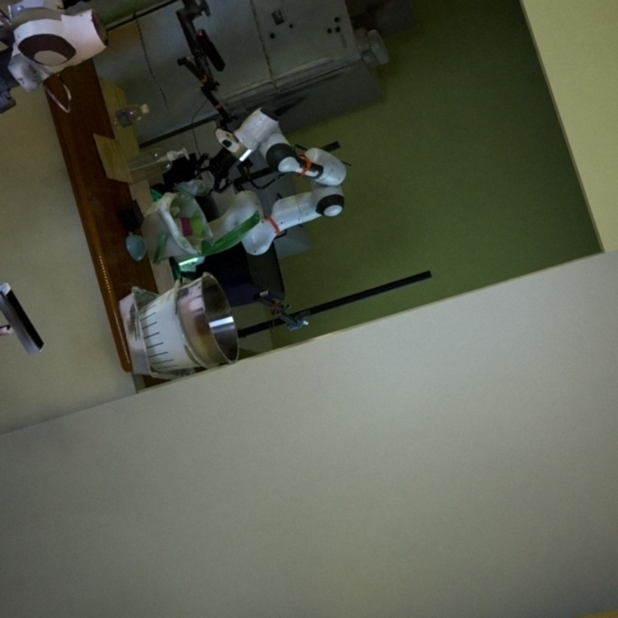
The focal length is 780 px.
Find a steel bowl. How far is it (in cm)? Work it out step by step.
Position in the image: (203, 322)
Edge pixels: (194, 280), (221, 362)
Span in pixels = sqrt((221 - 194)**2 + (362 - 280)**2) = 86 px
True span ~ 22.5 cm
Depth = focal length * true span / span in pixels = 780 * 22.5 / 86 = 204.1 cm
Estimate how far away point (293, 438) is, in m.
1.94
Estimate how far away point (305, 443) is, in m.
1.94
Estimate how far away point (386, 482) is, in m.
1.88
